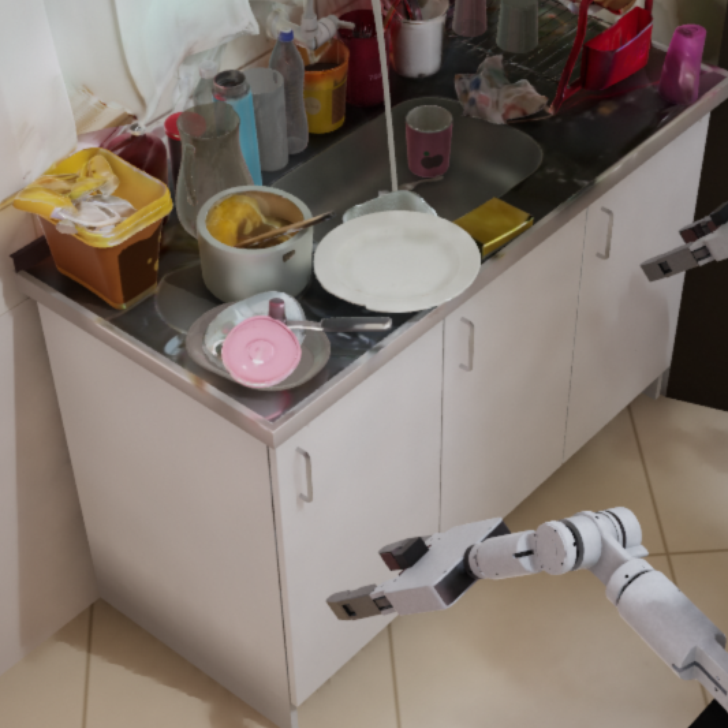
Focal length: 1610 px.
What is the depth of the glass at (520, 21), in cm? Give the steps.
Real span ~ 7.0 cm
Opposite edges: (498, 21), (538, 21)
Span in pixels = 538 - 498 = 40 px
Distance from the camera = focal length * real span / span in pixels = 1610 * 7.0 / 40 = 281.8 cm
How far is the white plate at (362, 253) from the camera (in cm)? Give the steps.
Real span ~ 25.6 cm
Opposite edges: (312, 261), (480, 261)
Span in pixels = 480 - 312 = 168 px
Distance from the camera = focal length * real span / span in pixels = 1610 * 25.6 / 168 = 245.3 cm
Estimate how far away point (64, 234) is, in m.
2.370
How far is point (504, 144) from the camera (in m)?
2.809
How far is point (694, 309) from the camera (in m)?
3.311
